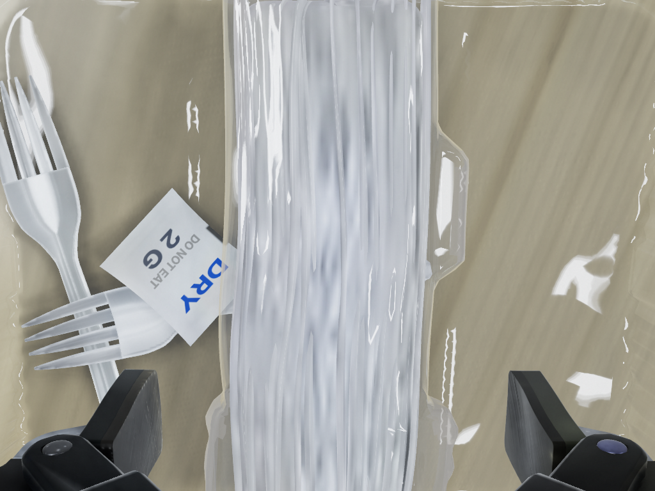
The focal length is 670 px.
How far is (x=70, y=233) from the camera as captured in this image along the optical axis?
25.3cm

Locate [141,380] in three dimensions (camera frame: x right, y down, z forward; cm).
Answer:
(-4.3, 3.1, 15.4)

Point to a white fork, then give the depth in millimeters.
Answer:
(33, 205), 252 millimeters

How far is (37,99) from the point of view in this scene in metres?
0.244

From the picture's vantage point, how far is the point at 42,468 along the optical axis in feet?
0.372

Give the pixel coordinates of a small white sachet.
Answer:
(181, 273)

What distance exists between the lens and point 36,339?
10.15 inches

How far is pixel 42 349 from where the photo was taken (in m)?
0.258

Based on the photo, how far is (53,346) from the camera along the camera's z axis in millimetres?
258

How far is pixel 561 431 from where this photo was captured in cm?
13.2

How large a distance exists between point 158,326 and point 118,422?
0.124m

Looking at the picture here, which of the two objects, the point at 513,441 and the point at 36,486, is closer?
the point at 36,486

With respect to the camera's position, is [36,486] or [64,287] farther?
[64,287]

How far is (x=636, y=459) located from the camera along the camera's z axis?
116mm

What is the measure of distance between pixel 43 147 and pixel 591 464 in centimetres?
21.4

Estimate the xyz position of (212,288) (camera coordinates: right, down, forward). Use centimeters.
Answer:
(-4.3, 1.6, 25.1)

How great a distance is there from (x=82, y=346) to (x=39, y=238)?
0.144 ft

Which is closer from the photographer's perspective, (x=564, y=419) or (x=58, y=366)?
(x=564, y=419)

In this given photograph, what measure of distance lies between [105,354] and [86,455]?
0.482ft
